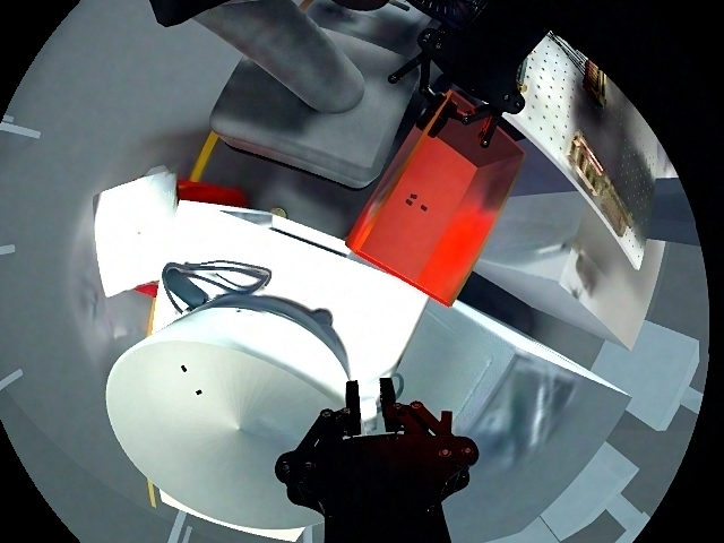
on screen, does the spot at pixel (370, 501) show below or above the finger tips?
Below
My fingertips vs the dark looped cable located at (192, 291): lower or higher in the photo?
Lower
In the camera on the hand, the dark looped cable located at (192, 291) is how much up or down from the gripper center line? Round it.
0.02m up
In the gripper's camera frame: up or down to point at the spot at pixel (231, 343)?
Up
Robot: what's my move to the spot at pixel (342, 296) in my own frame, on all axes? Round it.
0.02m left, then 0.00m up, then 0.17m forward
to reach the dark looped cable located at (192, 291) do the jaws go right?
No
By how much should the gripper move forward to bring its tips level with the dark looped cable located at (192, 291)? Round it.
Approximately 0.14m
